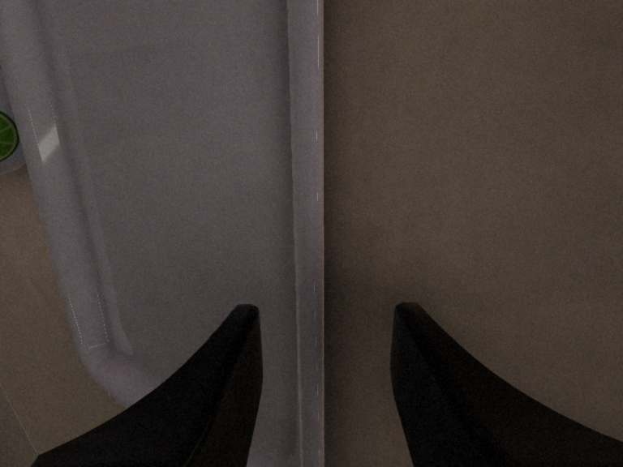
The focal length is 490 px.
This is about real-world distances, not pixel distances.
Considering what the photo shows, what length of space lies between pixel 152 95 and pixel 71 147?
8.3cm

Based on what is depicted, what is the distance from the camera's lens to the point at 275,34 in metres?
0.141

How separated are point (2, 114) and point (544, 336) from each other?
0.273 metres

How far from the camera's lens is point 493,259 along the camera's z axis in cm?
12.5

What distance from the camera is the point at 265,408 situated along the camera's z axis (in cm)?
21.1

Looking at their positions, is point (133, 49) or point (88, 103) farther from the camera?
point (88, 103)

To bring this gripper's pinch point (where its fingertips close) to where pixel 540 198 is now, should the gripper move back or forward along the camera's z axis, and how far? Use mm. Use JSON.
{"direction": "back", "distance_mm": 18}

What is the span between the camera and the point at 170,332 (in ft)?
0.801

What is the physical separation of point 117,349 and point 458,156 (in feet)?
0.814

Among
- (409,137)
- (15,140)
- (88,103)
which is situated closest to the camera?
(409,137)

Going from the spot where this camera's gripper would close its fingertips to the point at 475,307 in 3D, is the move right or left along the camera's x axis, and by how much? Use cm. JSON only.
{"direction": "right", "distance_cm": 4.1}

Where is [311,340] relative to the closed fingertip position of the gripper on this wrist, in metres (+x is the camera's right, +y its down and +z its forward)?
(-0.004, 0.007, 0.022)

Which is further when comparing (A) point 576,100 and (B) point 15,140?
(B) point 15,140

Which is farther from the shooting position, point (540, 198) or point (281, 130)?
point (281, 130)

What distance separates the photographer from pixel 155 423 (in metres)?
0.075

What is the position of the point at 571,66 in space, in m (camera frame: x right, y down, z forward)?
(0.054, -0.034, 0.100)

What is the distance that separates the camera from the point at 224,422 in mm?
87

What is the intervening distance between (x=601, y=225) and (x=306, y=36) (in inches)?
3.14

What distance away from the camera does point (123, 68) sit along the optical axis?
195mm

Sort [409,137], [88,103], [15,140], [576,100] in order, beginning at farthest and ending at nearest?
[15,140], [88,103], [409,137], [576,100]

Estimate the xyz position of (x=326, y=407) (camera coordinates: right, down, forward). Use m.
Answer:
(0.006, 0.068, 0.189)

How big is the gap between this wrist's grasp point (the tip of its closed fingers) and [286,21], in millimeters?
87

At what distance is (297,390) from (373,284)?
6.4 centimetres

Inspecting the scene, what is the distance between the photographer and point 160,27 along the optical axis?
0.567ft

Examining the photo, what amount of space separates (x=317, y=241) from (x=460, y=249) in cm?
3.9

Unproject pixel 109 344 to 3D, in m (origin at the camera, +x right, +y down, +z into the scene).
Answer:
(-0.123, 0.068, 0.296)

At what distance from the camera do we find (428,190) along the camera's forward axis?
0.427 feet
